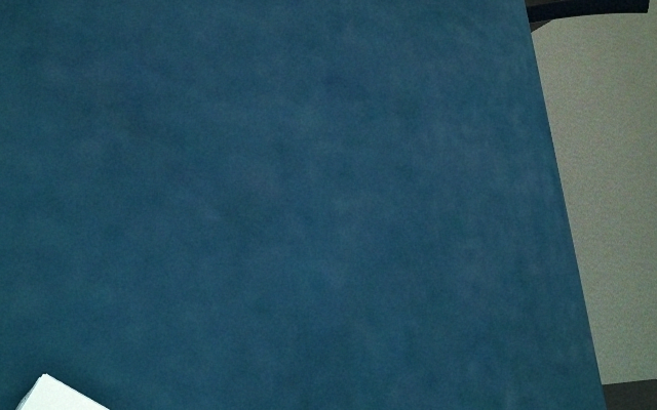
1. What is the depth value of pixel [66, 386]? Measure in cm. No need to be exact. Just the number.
23
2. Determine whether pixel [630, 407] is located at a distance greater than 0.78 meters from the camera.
No
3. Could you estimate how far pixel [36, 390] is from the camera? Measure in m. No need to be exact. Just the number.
0.22
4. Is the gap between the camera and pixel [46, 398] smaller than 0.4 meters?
Yes
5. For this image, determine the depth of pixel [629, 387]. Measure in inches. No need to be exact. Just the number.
20
